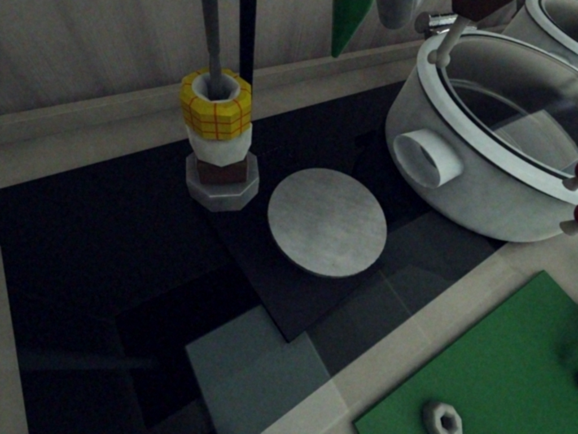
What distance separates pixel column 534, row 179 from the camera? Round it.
about 26 cm
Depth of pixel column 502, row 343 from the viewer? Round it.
about 29 cm
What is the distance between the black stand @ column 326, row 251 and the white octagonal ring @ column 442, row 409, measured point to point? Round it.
about 18 cm
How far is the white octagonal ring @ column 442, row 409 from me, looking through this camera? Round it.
about 24 cm
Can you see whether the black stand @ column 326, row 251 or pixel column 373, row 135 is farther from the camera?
pixel column 373, row 135
